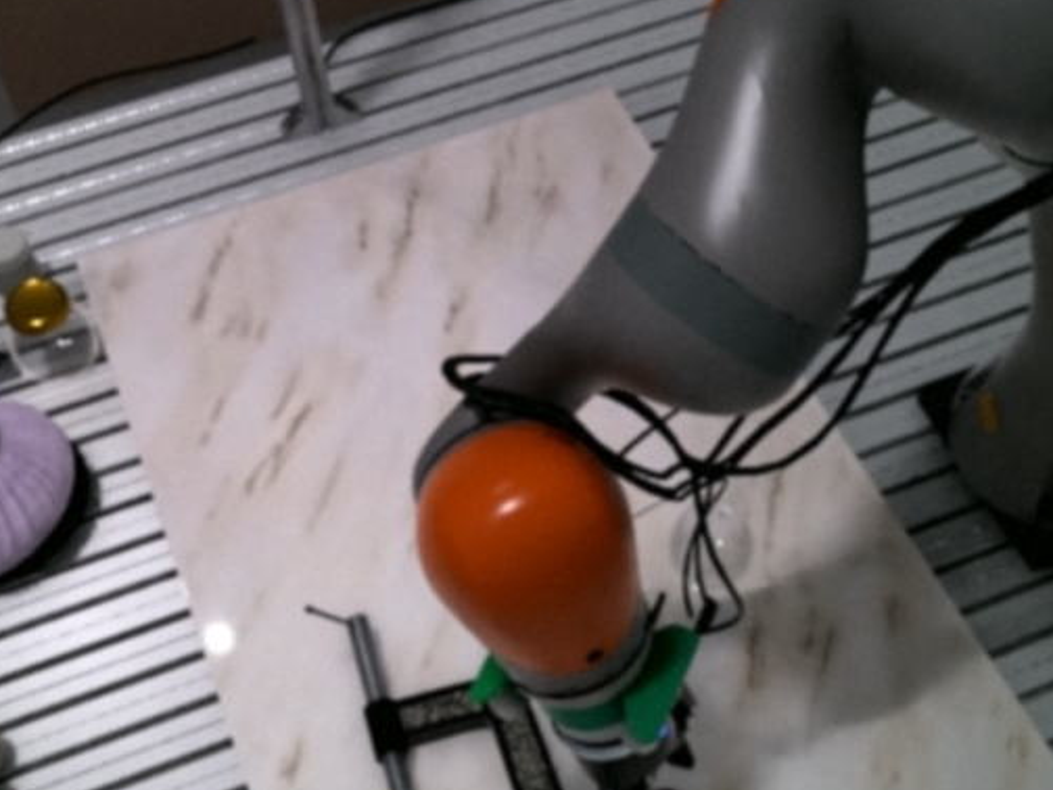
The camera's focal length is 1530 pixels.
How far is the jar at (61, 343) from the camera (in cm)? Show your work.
Real size ≈ 8.0 cm
Endpoints: (16, 364), (95, 329)
Apparent size = √((95 − 16)² + (364 − 329)²) = 86 px
Depth = focal length × real size / apparent size = 1530 × 8.0 / 86 = 142.3 cm
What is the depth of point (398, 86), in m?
1.712
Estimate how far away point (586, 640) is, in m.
0.912
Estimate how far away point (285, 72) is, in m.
1.733
